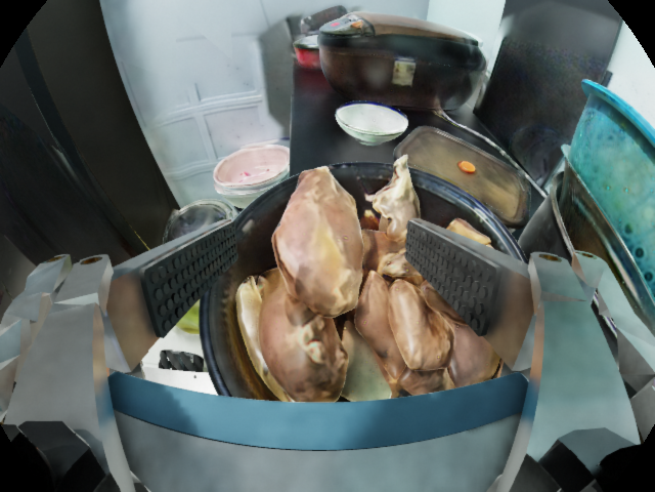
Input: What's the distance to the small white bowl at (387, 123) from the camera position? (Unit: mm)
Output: About 402 millimetres.
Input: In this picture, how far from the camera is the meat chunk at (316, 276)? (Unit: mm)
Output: About 170 millimetres.
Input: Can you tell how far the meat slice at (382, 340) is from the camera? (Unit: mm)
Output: About 187 millimetres.
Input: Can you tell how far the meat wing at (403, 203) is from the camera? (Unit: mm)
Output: About 235 millimetres.
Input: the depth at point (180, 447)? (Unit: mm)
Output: About 13 millimetres.
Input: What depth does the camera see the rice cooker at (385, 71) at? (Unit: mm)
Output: About 396 millimetres.
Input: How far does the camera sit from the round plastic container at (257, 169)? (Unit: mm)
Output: About 1061 millimetres.
